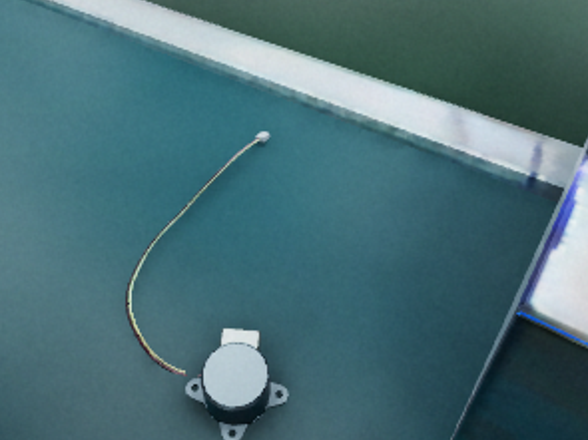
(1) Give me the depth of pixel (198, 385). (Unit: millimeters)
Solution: About 189 mm
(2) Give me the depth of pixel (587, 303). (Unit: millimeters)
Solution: About 105 mm
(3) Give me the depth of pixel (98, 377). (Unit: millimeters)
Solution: About 198 mm
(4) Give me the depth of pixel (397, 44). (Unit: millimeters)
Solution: About 381 mm
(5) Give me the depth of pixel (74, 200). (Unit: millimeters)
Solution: About 267 mm
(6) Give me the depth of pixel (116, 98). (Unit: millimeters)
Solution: About 335 mm
